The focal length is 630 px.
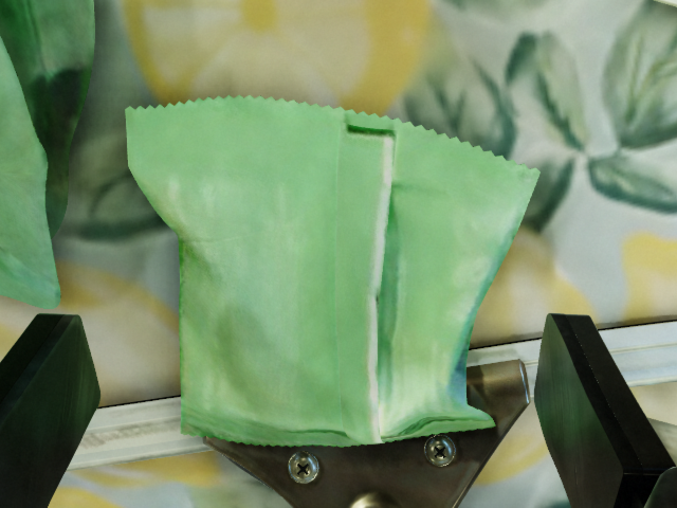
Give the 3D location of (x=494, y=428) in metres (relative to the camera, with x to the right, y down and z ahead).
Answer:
(0.042, 0.047, 0.171)

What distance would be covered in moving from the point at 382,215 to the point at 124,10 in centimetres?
8.1

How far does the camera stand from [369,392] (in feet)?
0.479

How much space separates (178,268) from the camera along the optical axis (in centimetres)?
17.6

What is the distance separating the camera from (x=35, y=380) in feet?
0.329

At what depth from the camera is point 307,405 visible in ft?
0.508

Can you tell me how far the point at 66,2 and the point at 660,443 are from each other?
0.137 metres

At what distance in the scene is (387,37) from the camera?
0.154 metres

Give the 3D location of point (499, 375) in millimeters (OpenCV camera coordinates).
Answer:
(44, 33, 173)

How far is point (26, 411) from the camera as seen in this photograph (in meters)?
0.098

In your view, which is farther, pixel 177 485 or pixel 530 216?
pixel 177 485

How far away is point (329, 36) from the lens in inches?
6.07

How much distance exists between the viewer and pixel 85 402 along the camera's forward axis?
118 mm

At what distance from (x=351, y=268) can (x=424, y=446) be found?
63 mm

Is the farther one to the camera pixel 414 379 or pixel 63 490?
pixel 63 490

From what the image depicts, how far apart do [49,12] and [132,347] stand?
0.092 meters

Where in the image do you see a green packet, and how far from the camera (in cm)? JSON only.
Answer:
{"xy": [333, 215], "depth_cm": 14.0}

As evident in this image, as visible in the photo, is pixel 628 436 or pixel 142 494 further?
pixel 142 494
